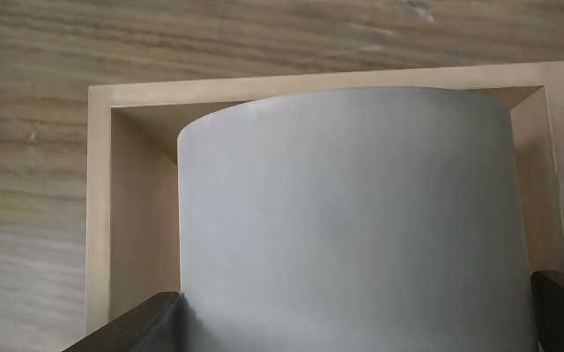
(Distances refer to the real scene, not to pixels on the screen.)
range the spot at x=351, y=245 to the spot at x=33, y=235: 6.7 in
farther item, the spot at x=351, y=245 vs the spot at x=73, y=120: The spot at x=73, y=120
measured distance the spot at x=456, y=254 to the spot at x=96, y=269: 3.1 in
